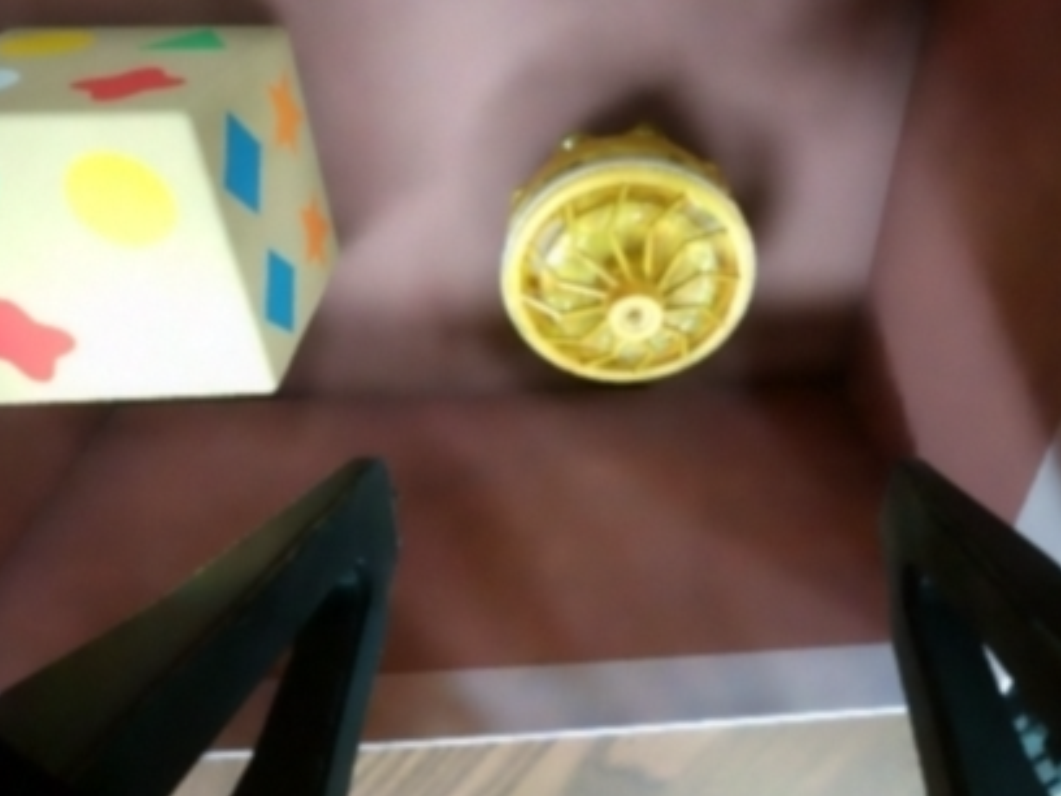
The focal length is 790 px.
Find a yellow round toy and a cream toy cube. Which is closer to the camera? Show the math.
Yellow round toy: pixel (615, 279), depth ≈ 15.0 cm
Cream toy cube: pixel (159, 222), depth ≈ 11.7 cm
Compare the depths: 11.7 < 15.0
Closer: cream toy cube
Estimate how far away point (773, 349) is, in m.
0.202
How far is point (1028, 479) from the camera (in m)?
0.126
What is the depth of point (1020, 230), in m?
0.126
